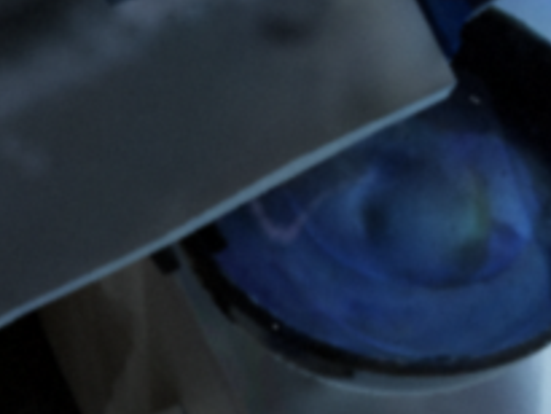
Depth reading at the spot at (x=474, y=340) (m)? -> 0.455
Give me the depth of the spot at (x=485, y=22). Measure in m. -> 0.501
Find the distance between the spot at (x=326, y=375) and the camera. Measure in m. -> 0.413
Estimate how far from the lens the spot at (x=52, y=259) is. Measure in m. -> 0.230
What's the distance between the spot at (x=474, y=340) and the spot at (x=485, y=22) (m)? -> 0.140
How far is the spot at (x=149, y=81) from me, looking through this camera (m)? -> 0.234
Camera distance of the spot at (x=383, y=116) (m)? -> 0.235
